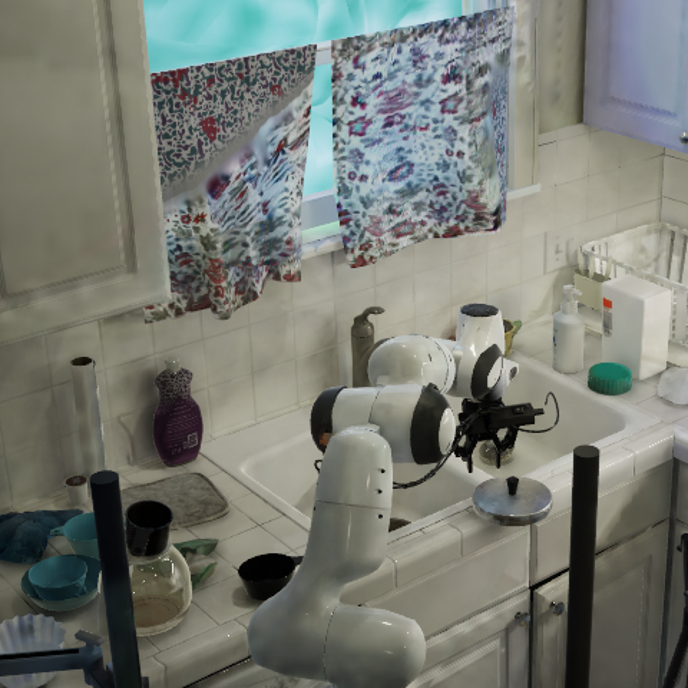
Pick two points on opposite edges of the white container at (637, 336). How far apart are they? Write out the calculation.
Actual size ≈ 23.6 cm
Opposite edges: (637, 276), (637, 379)
Apparent size = 379 - 276 = 103 px
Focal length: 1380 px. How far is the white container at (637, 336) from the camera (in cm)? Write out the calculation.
Distance from the camera = focal length * actual size / apparent size = 1380 * 23.6 / 103 = 316.2 cm
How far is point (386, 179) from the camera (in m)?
2.95
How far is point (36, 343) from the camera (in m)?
2.60
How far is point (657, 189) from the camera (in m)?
3.60
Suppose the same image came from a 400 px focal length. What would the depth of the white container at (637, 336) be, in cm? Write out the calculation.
Distance from the camera = focal length * actual size / apparent size = 400 * 23.6 / 103 = 91.7 cm
